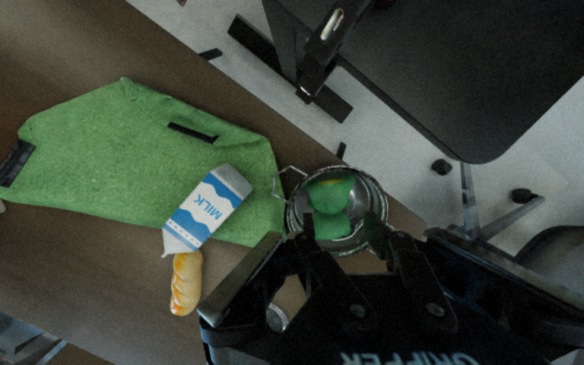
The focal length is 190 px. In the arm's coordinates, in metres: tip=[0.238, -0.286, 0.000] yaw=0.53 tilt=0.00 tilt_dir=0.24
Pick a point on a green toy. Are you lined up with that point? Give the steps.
Green toy: at (323, 192)
Going straight down, the gripper lands at: (332, 212)
Gap right in the image: about -0.009 m
Gap up in the image: about 0.019 m
Image right, in the arm's axes = (cos(yaw), sin(yaw)) = (cos(0.53), sin(0.53)) = (0.863, 0.506)
Image up, in the arm's axes = (-sin(yaw), cos(yaw)) = (-0.506, 0.863)
Move = gap right * image right + gap up * image up = -0.009 * (0.863, 0.506) + 0.019 * (-0.506, 0.863) = (-0.017, 0.012) m
Goal = tip + move = (0.238, -0.286) + (-0.017, 0.012) = (0.221, -0.274) m
Distance to move = sqrt((-0.017)^2 + 0.012^2) = 0.021 m
Lined up (within 0.02 m)? 0.021 >= 0.02, so no
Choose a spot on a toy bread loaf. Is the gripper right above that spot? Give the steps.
Toy bread loaf: at (182, 263)
Going straight down, the gripper lands at: (332, 212)
Gap right in the image: about -0.165 m
Gap up in the image: about -0.061 m
Image right, in the arm's axes = (cos(yaw), sin(yaw)) = (cos(0.53), sin(0.53)) = (0.863, 0.506)
Image up, in the arm's axes = (-sin(yaw), cos(yaw)) = (-0.506, 0.863)
Move = gap right * image right + gap up * image up = -0.165 * (0.863, 0.506) + (-0.061) * (-0.506, 0.863) = (-0.112, -0.136) m
Goal = tip + move = (0.238, -0.286) + (-0.112, -0.136) = (0.126, -0.422) m
Distance to move = sqrt((-0.112)^2 + (-0.136)^2) = 0.176 m
Lined up (within 0.02 m)? 0.176 >= 0.02, so no
